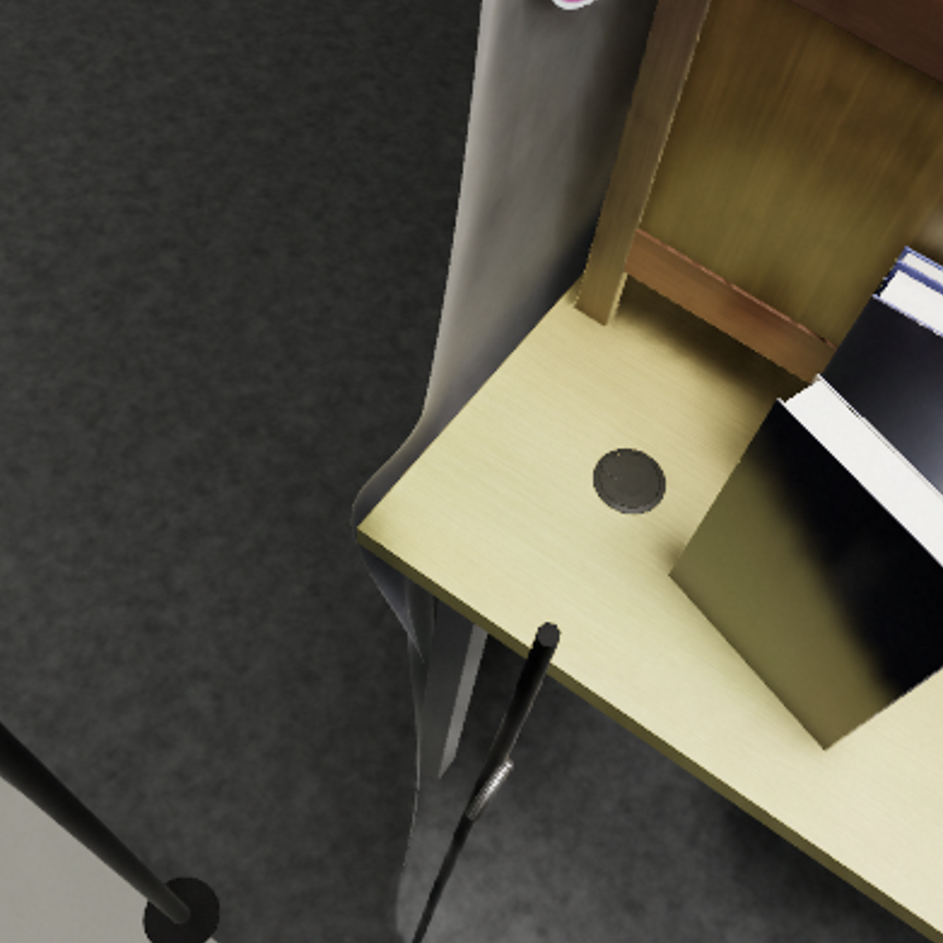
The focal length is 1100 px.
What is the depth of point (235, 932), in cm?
136.3
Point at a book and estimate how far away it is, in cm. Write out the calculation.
Pixel: (804, 575)
Edges: (733, 471), (935, 673)
Span in pixels = √((935 - 733)² + (673 - 471)²) = 286 px
True span ≈ 17.2 cm
Depth = focal length · true span / span in pixels = 1100 · 17.2 / 286 = 66.2 cm
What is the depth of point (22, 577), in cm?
153.1
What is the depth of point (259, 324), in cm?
178.0
